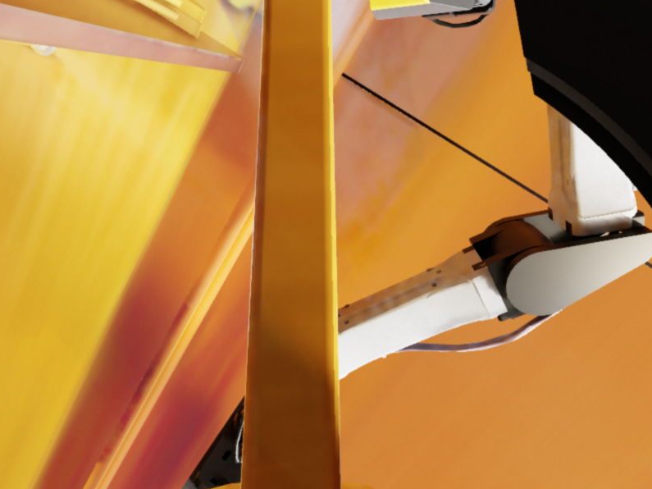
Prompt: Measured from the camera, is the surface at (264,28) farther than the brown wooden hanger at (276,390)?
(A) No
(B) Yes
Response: (B) Yes

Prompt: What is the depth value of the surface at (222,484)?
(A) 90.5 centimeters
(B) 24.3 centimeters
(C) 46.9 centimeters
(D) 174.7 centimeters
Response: (C) 46.9 centimeters

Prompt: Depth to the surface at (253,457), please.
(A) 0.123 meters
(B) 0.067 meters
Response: (B) 0.067 meters

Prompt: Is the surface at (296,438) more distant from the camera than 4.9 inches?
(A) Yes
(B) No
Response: (B) No

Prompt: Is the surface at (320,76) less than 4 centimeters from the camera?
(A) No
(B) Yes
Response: (A) No

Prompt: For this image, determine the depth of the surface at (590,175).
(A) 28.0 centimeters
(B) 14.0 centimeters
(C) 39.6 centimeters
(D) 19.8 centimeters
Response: (C) 39.6 centimeters

